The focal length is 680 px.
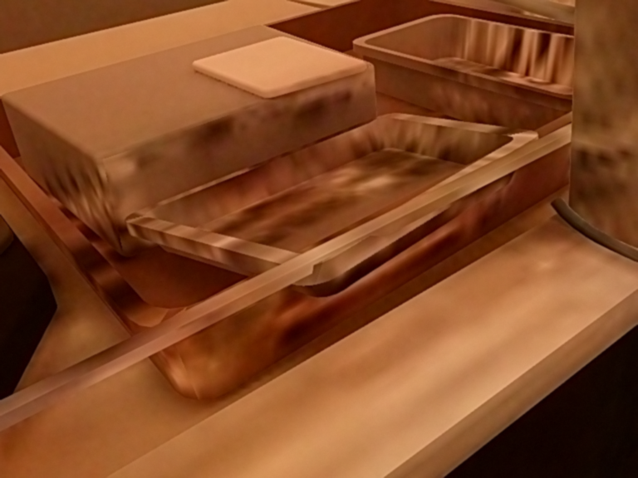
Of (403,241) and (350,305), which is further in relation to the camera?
(350,305)

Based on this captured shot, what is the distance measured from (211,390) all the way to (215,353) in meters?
0.021

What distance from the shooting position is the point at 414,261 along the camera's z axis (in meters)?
0.349

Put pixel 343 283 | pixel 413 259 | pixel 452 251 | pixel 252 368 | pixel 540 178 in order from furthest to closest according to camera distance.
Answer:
pixel 540 178 > pixel 452 251 > pixel 413 259 > pixel 252 368 > pixel 343 283

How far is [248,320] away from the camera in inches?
11.15

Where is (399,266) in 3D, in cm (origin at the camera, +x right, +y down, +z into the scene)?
(4.1, 1.4, 34.2)

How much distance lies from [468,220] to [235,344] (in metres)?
0.152

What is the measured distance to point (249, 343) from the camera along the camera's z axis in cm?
29.0

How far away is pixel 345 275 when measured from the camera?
10.70 inches

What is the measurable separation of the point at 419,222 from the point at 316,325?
0.072 meters

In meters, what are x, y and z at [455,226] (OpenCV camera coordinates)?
(0.073, -0.007, 0.361)

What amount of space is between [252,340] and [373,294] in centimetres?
7.4

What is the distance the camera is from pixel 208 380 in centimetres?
28.4

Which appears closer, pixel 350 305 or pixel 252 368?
pixel 252 368

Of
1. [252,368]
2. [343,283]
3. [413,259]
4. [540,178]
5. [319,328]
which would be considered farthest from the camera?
[540,178]

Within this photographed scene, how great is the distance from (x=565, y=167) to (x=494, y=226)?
0.223 ft

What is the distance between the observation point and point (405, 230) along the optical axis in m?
0.279

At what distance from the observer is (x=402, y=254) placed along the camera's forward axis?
0.339 m

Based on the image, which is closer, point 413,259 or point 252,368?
point 252,368

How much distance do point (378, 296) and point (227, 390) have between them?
0.092 metres

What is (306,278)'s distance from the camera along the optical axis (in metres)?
0.255

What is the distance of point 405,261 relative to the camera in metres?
0.344

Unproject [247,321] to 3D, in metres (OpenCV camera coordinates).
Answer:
(-0.030, 0.035, 0.283)
